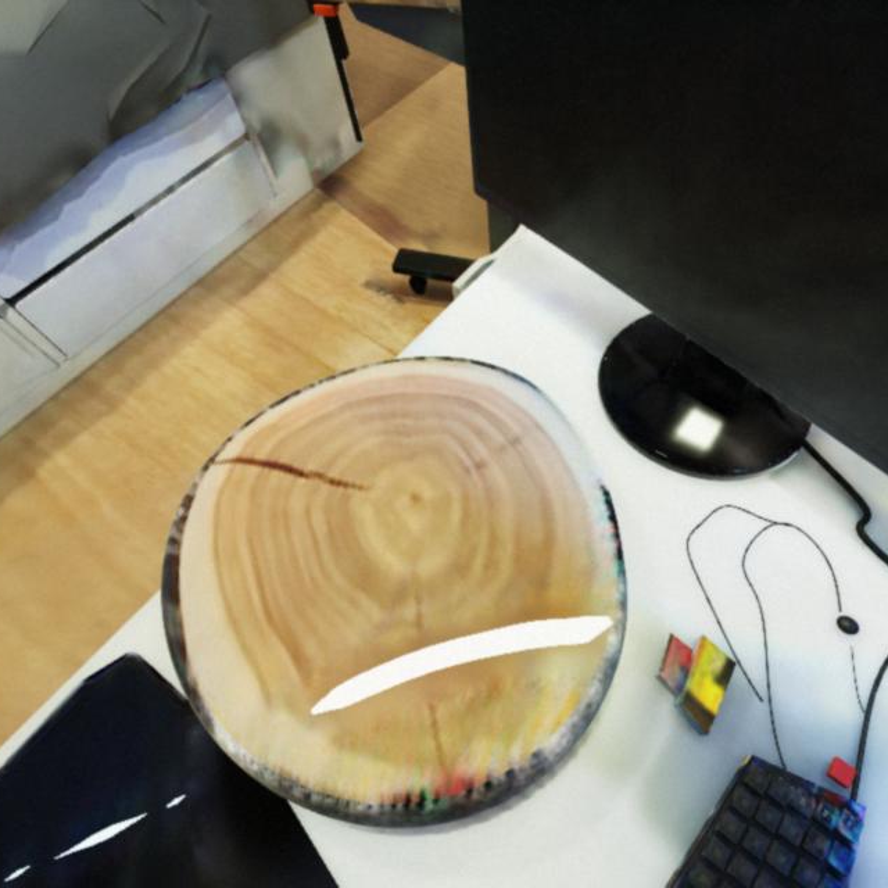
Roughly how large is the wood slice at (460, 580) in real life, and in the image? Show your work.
Actual size ~ 33.7 cm
Edges: (169, 653), (621, 540)
Size in pixels = sqrt((621 - 169)**2 + (653 - 540)**2) = 466 px
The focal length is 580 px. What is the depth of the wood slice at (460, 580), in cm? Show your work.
Depth = focal length * actual size / size in pixels = 580 * 33.7 / 466 = 41.9 cm
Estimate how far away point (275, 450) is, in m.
0.48
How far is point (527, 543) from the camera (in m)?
0.44
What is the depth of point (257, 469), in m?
0.47
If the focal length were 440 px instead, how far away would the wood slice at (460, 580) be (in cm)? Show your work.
Depth = focal length * actual size / size in pixels = 440 * 33.7 / 466 = 31.8 cm
